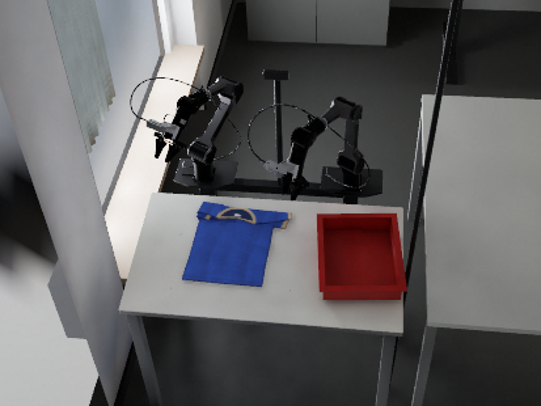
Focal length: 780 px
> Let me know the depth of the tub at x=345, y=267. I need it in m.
2.81 m
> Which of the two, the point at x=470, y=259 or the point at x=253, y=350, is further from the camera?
the point at x=253, y=350
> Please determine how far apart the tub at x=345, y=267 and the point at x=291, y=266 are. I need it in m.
0.19 m
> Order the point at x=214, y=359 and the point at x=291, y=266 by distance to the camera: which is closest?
the point at x=291, y=266
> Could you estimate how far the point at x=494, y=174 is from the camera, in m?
3.12 m
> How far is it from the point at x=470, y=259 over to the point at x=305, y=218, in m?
0.63 m
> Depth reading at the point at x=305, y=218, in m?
3.00 m
